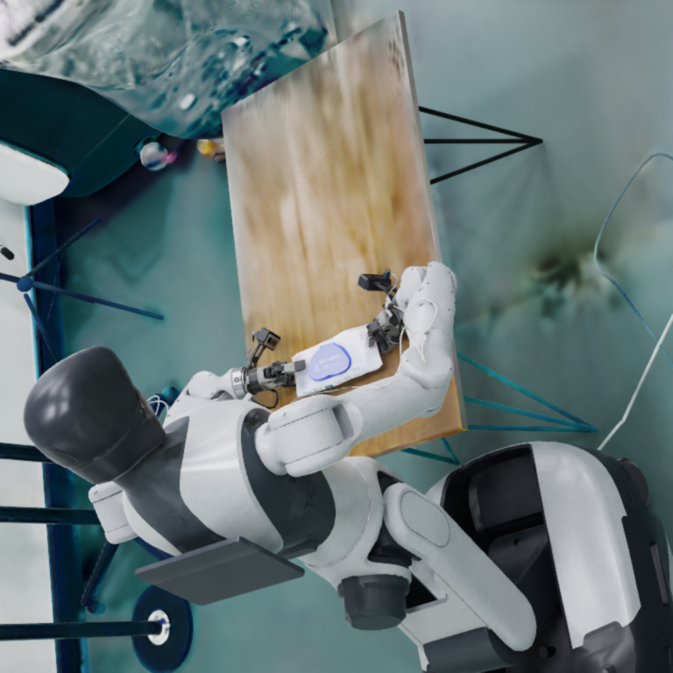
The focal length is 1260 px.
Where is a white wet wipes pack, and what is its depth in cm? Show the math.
Position in the image: (333, 365)
Edges: (325, 340), (342, 382)
Apparent size = sqrt((342 - 325)**2 + (382 - 340)**2) = 45 px
True size ~ 10.6 cm
Distance = focal length * true size / apparent size = 1260 * 10.6 / 45 = 296.8 cm
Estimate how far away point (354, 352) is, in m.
2.80
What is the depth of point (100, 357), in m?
2.12
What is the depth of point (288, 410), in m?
2.14
